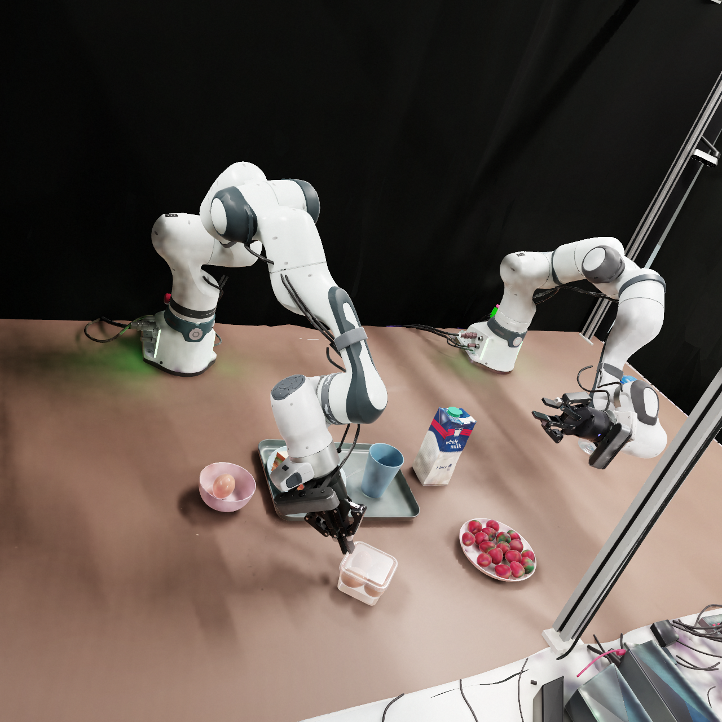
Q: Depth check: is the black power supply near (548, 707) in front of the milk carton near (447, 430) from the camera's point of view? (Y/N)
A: Y
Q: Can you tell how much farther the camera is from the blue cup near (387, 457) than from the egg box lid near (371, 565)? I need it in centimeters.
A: The blue cup near (387, 457) is 27 centimetres farther back.
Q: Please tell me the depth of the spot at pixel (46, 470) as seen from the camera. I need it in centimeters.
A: Looks like 148 centimetres.
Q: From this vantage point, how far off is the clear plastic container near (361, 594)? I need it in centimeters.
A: Somewhere near 143 centimetres.
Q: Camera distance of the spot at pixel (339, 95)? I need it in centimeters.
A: The depth is 193 centimetres.
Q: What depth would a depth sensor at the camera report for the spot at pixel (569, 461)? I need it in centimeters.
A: The depth is 212 centimetres.
